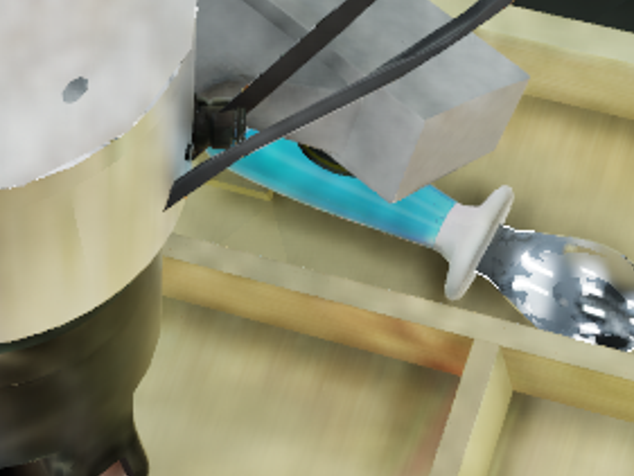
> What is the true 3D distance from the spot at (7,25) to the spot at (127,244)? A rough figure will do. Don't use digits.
Three inches
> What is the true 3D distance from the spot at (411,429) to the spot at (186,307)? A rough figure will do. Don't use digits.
Three inches
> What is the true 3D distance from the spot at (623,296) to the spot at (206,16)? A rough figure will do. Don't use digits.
Seven inches
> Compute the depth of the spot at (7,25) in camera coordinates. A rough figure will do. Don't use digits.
Fourteen inches
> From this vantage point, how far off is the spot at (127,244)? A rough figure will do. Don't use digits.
Sixteen inches
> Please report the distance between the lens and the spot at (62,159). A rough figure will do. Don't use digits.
Fifteen inches
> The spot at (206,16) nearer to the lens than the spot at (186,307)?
Yes
